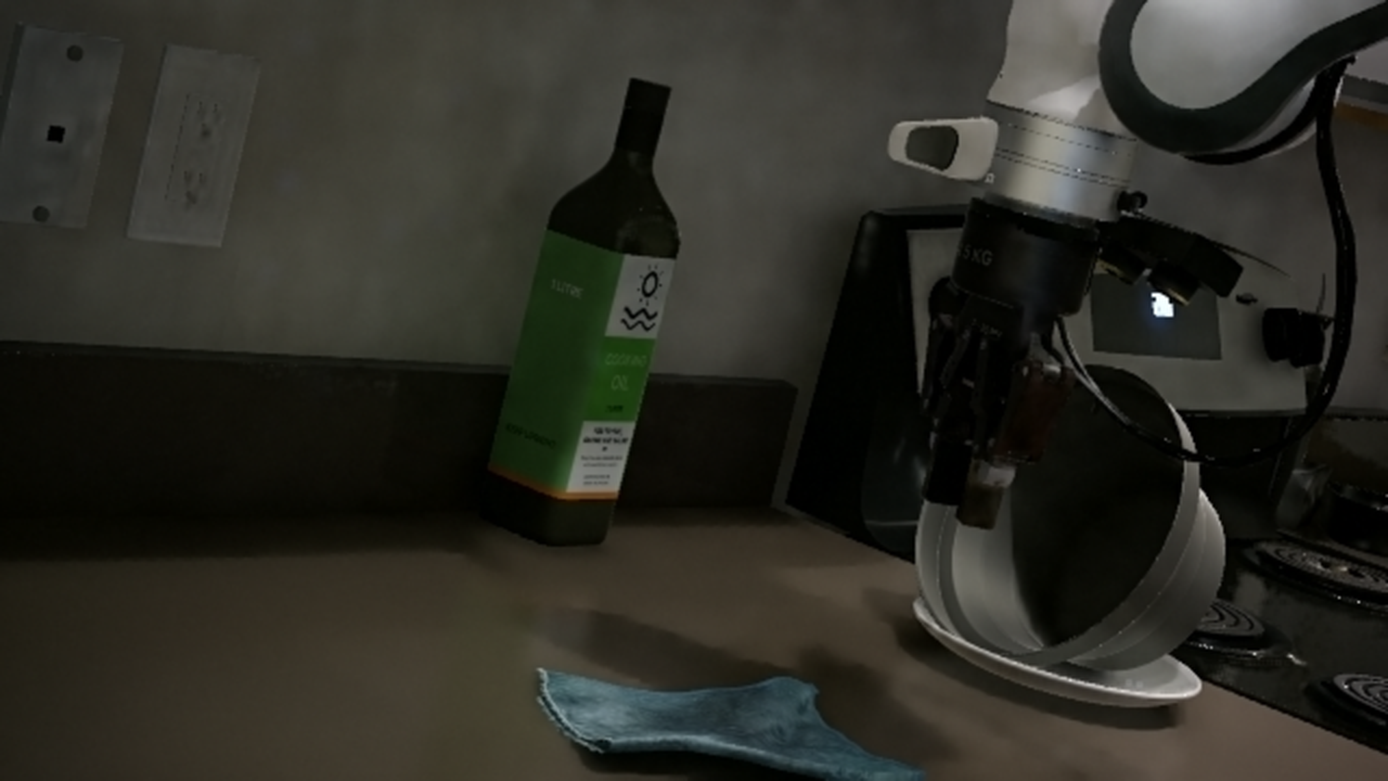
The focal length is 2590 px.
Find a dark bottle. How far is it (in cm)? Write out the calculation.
Location: (601, 259)
Edges: (536, 542), (644, 111)
Apparent span = sqrt((644 - 536)**2 + (542 - 111)**2) = 444 px
Real span ~ 30.3 cm
Distance from the camera = focal length * real span / apparent span = 2590 * 30.3 / 444 = 176.8 cm
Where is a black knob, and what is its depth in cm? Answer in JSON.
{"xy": [1278, 341], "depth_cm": 252.4}
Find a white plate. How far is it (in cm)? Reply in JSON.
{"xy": [1139, 682], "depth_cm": 178.2}
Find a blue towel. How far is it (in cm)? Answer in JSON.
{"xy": [797, 745], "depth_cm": 144.5}
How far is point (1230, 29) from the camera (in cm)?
126.0
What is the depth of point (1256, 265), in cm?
253.3
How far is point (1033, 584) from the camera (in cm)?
185.0
